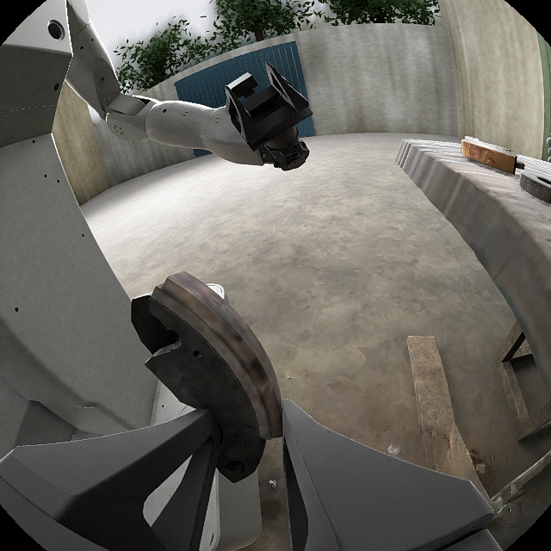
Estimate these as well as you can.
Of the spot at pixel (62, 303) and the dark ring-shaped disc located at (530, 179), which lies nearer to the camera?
The dark ring-shaped disc located at (530, 179) is closer to the camera.
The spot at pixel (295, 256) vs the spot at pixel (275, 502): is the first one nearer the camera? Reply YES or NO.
NO
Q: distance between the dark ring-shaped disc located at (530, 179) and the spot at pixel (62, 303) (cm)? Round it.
Roughly 42 cm in a straight line.
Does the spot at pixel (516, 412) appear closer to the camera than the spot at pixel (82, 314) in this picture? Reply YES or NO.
NO
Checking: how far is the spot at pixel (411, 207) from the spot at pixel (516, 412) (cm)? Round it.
I get 111 cm.
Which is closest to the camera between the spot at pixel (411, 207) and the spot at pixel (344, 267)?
The spot at pixel (344, 267) is nearer.
